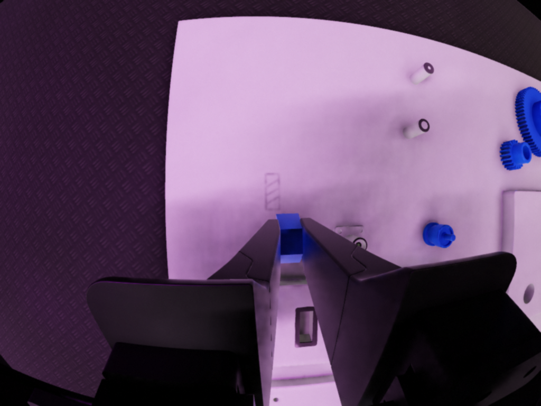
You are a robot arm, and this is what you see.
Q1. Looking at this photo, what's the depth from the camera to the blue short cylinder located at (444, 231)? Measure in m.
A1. Around 0.139 m

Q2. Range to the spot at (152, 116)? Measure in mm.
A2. Around 150 mm

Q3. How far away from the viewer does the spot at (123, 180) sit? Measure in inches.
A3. Around 5.9 in

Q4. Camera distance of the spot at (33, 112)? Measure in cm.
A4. Around 14.5 cm

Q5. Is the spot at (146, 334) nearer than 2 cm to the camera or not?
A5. No

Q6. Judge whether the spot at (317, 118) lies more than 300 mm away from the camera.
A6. No

